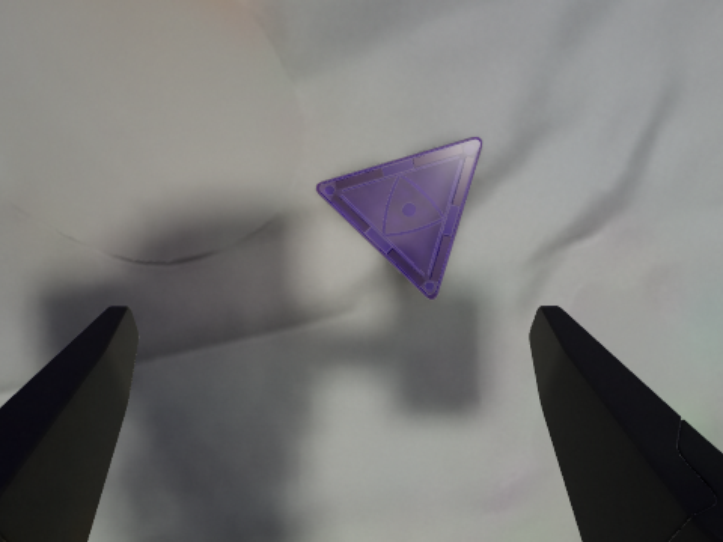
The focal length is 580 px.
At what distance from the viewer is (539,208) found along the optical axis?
0.254m

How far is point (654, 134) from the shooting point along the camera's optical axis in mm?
246

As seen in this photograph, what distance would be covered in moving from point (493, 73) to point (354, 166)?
68mm

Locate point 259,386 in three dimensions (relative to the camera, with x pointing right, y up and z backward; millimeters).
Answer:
(-49, -55, -276)

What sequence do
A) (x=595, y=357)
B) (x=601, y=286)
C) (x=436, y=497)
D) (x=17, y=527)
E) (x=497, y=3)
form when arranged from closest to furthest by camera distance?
(x=17, y=527) < (x=595, y=357) < (x=497, y=3) < (x=601, y=286) < (x=436, y=497)

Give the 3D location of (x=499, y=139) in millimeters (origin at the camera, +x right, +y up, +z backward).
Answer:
(58, 55, -248)

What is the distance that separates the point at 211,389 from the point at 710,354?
0.228 m

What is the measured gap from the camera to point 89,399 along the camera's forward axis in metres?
0.102

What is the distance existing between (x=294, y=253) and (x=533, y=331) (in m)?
0.151

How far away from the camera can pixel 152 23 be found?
23.9 cm

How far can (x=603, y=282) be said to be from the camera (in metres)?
0.261

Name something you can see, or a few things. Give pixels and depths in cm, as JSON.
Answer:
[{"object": "purple triangle tile", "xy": [430, 182], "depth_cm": 24.7}]

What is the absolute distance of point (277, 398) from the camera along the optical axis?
10.91 inches

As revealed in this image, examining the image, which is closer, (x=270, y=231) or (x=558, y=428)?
(x=558, y=428)

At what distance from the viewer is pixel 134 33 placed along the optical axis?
0.240 metres

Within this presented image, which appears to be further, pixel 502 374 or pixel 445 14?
pixel 502 374

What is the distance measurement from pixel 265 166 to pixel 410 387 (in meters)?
0.122

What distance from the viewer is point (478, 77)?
0.242 m
